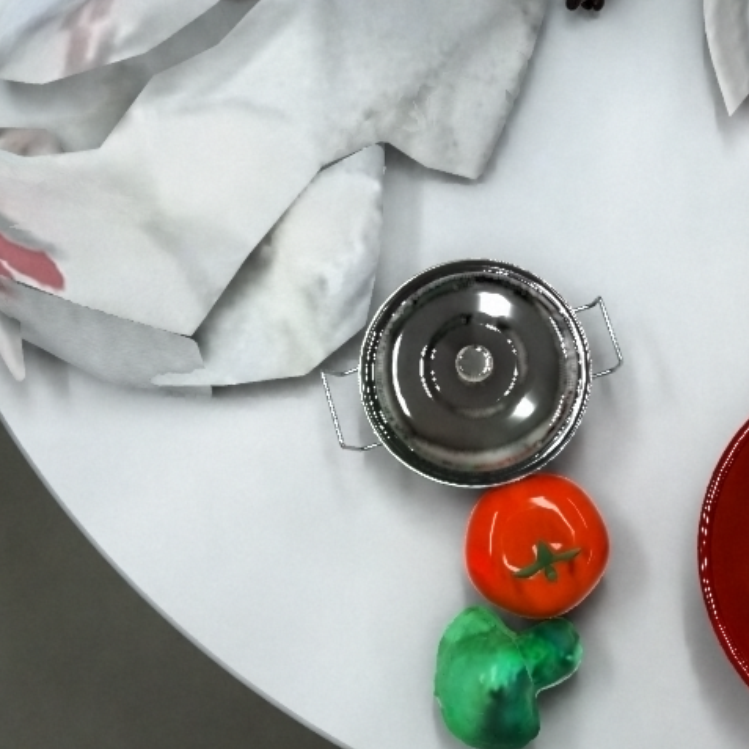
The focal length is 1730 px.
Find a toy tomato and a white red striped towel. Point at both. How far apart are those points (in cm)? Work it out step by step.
Toy tomato: pixel (528, 548), depth ~ 71.5 cm
White red striped towel: pixel (211, 109), depth ~ 77.3 cm
Gap in the image plane ~ 23.2 cm
Depth gap = 77.3 - 71.5 = 5.8 cm
Straight-line distance = sqrt(gap in the image plane**2 + depth gap**2) = sqrt(23.2**2 + 5.8**2) = 23.9 cm
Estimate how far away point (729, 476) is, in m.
0.706
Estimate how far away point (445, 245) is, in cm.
79.4
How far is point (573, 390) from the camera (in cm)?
73.1
